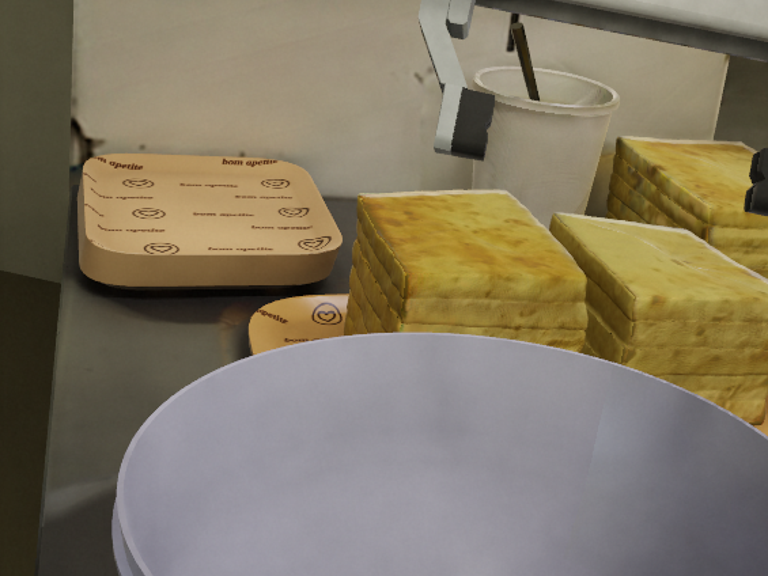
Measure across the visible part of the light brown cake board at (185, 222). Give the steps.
Real size ≈ 17.9 cm
Endpoints: (77, 222), (334, 222)
Size in pixels = 334 - 77 = 257 px
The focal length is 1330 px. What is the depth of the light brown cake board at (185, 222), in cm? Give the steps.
Depth = focal length * real size / size in pixels = 1330 * 17.9 / 257 = 92.6 cm
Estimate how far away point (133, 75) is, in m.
1.044
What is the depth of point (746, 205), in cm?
38.4
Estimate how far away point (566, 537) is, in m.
0.585
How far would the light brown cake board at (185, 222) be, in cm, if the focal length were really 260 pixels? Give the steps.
Depth = focal length * real size / size in pixels = 260 * 17.9 / 257 = 18.1 cm
